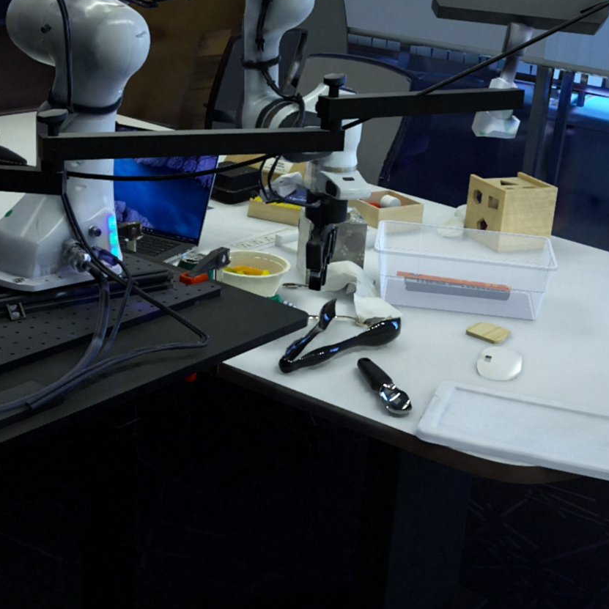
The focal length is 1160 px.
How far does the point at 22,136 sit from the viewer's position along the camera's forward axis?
3.256 meters

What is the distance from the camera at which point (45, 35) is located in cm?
155.4

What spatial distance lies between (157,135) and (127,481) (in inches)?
41.08

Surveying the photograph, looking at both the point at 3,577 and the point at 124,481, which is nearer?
the point at 124,481

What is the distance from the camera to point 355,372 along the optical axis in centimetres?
188.5

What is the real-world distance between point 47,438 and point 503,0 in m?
2.320

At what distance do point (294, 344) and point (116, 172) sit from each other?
2.610ft

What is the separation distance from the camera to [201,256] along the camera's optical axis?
1.996 meters

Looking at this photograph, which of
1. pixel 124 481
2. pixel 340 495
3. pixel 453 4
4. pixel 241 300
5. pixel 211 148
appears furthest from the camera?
pixel 340 495

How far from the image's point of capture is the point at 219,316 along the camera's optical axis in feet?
5.489

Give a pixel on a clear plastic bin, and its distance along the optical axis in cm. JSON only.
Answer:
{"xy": [463, 264], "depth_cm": 212.5}

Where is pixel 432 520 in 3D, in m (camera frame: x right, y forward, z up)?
(0.265, 2.414, -0.447)

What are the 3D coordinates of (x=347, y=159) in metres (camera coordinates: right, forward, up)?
(0.071, 1.946, 0.244)

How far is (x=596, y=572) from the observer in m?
2.762

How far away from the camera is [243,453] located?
318.0cm

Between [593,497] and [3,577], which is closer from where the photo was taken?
[3,577]

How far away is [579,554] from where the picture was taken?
283.1 centimetres

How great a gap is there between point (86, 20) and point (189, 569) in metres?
1.500
